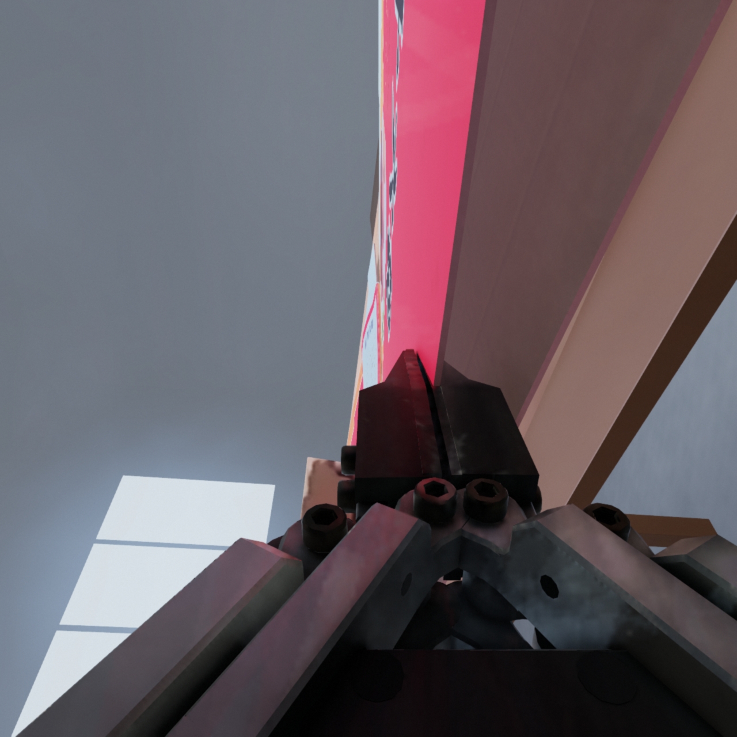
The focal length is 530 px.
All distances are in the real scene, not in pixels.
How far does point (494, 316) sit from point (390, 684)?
3.77 inches

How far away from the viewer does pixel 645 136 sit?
7.0 centimetres

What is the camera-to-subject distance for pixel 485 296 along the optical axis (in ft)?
0.444

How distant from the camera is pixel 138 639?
4.1 cm

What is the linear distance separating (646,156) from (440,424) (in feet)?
0.156

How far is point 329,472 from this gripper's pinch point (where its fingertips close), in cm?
48.7

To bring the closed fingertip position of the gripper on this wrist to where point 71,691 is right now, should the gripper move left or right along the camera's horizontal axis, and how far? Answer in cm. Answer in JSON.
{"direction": "left", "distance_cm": 3.3}

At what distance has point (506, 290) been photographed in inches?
4.70

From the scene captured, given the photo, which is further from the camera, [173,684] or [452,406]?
[452,406]

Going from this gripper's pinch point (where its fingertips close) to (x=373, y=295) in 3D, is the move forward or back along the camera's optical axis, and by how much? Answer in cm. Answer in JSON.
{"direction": "forward", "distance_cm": 43.1}

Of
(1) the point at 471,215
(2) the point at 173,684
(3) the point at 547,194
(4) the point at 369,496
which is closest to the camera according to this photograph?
(2) the point at 173,684

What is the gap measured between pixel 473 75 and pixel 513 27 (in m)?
0.090

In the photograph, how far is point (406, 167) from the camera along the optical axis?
158mm

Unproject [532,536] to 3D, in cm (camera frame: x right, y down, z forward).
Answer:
(1.7, 1.7, 5.3)

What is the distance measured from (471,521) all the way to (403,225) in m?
0.122

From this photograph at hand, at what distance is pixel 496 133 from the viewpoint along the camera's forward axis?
0.458 ft

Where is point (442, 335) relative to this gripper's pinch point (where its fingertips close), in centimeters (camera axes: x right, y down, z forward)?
(0.1, -0.2, -4.5)

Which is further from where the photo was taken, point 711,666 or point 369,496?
point 369,496

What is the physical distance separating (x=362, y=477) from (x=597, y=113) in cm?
6.7

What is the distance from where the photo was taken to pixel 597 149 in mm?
82

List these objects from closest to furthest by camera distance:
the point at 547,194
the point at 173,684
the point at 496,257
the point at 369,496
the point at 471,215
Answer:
the point at 173,684 < the point at 369,496 < the point at 547,194 < the point at 496,257 < the point at 471,215

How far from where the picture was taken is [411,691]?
0.139 ft

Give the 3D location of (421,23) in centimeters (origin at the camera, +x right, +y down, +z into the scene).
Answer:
(1.2, -7.6, 11.6)

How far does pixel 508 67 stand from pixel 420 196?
4.6cm

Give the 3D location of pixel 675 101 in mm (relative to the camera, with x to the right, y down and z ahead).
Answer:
(38, -33, 65)

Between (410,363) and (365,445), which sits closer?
(365,445)

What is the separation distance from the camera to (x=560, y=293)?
0.091 meters
